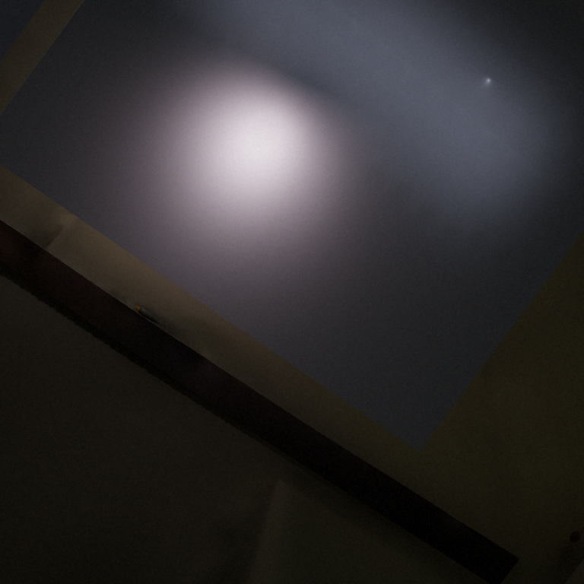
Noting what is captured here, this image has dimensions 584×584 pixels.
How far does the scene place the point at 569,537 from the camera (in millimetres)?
4412

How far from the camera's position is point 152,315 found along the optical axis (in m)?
3.871

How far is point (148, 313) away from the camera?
3.866 metres

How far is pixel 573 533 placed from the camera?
441.1cm
